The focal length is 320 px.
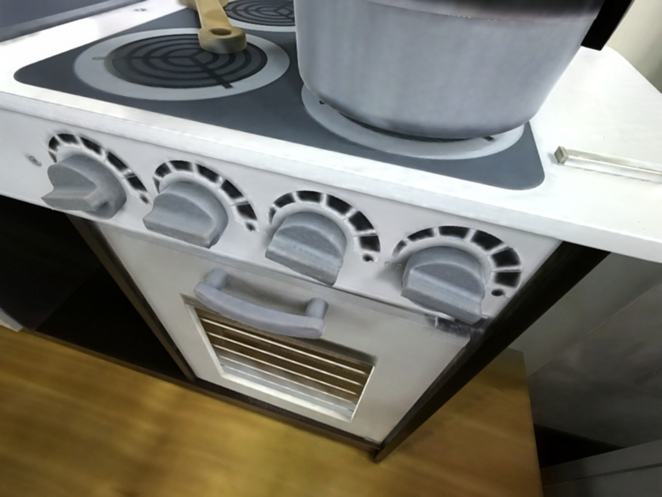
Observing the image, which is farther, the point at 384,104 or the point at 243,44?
the point at 243,44

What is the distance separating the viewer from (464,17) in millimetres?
92

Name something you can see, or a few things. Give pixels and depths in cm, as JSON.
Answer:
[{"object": "hob knob", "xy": [206, 226], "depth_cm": 17.5}, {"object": "wooden spoon", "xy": [227, 41], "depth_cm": 19.4}, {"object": "small silver bar", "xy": [625, 164], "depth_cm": 13.3}]

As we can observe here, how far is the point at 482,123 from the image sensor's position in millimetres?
119

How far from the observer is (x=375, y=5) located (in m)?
0.10

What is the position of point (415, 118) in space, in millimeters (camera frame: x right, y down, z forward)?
(31, -48, 118)

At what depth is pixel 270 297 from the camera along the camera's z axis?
247 mm

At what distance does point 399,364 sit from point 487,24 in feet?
0.76

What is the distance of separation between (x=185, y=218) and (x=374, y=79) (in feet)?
0.40

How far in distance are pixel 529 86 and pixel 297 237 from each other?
0.11 meters

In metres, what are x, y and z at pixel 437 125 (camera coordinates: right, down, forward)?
(0.039, -0.045, 0.119)

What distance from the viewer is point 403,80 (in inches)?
4.29

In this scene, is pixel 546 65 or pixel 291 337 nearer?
pixel 546 65

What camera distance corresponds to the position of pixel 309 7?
0.12 meters

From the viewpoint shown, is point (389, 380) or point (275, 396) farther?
point (275, 396)

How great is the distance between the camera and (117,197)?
19.3cm

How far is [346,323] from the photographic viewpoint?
241mm

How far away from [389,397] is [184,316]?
0.729 feet
